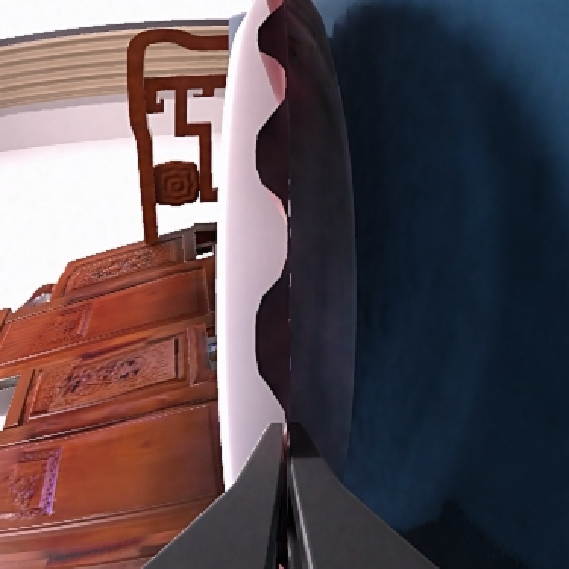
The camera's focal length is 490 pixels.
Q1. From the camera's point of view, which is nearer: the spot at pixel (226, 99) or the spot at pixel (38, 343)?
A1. the spot at pixel (226, 99)

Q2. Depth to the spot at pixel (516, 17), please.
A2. approx. 139 millimeters

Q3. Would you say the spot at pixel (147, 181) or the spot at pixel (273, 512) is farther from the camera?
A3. the spot at pixel (147, 181)

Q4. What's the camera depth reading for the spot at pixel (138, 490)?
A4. approx. 624 millimeters

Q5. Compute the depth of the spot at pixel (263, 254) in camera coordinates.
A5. approx. 125 millimeters

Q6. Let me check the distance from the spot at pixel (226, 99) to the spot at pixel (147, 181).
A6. approx. 1149 millimeters

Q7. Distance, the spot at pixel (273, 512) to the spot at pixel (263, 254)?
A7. approx. 71 millimeters

